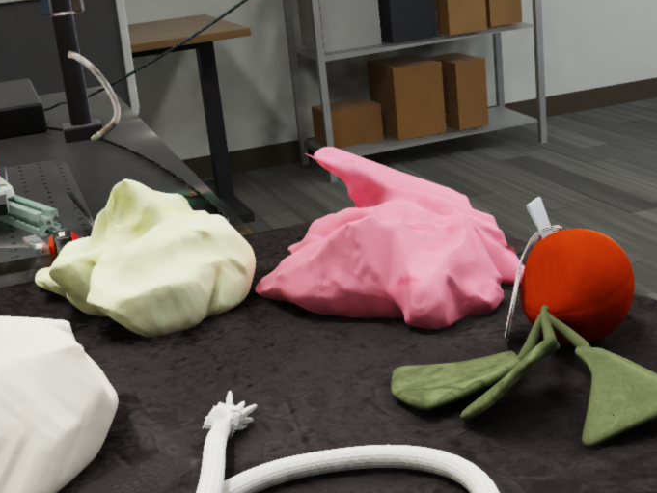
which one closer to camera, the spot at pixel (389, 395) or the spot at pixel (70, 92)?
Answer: the spot at pixel (389, 395)
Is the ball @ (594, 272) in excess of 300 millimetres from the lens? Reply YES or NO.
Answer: YES
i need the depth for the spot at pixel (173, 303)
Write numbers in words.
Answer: seven hundred ninety-seven millimetres
